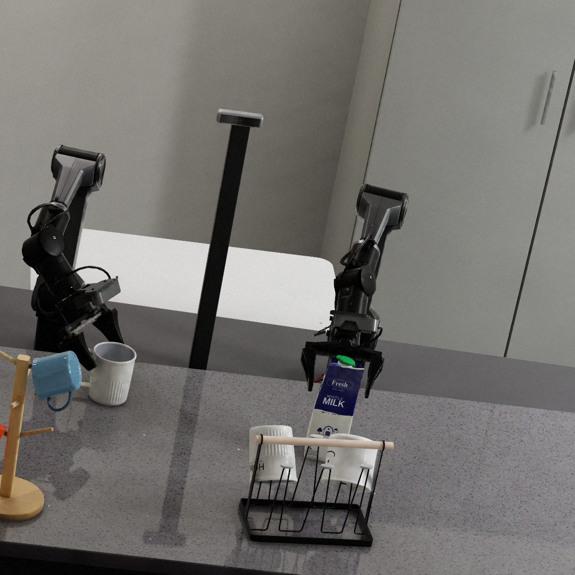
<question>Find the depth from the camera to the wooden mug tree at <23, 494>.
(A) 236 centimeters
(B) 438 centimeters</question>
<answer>B</answer>
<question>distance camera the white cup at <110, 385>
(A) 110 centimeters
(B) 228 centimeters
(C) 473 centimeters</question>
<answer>C</answer>
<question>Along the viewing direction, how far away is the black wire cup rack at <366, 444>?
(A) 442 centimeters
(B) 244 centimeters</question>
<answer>A</answer>
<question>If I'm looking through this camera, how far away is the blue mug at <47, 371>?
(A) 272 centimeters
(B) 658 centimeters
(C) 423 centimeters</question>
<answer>C</answer>
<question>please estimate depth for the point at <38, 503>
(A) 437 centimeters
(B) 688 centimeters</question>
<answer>A</answer>
